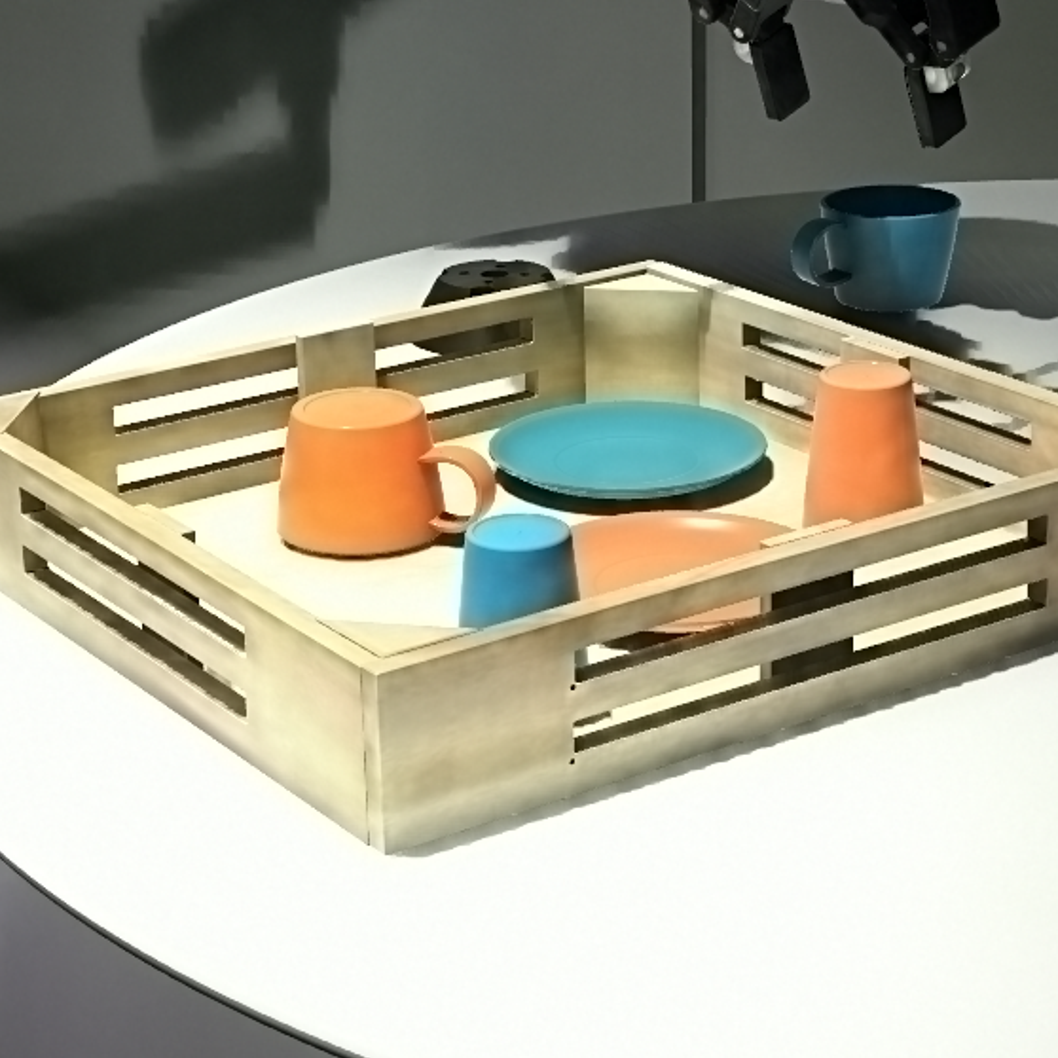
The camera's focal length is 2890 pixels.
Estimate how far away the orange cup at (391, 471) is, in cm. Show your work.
True size ≈ 7.1 cm
Edges: (281, 471), (492, 471)
Apparent size = 492 − 281 = 211 px
Distance = focal length × true size / apparent size = 2890 × 7.1 / 211 = 97.2 cm
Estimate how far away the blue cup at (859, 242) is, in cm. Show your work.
True size ≈ 6.6 cm
Edges: (798, 232), (951, 257)
Apparent size = √((951 − 798)² + (257 − 232)²) = 155 px
Distance = focal length × true size / apparent size = 2890 × 6.6 / 155 = 123.1 cm
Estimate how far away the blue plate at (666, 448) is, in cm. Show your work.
True size ≈ 9.9 cm
Edges: (487, 449), (766, 449)
Apparent size = 766 − 487 = 279 px
Distance = focal length × true size / apparent size = 2890 × 9.9 / 279 = 102.5 cm
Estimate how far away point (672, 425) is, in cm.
106.3
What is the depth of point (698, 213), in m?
1.389
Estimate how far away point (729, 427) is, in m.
1.050
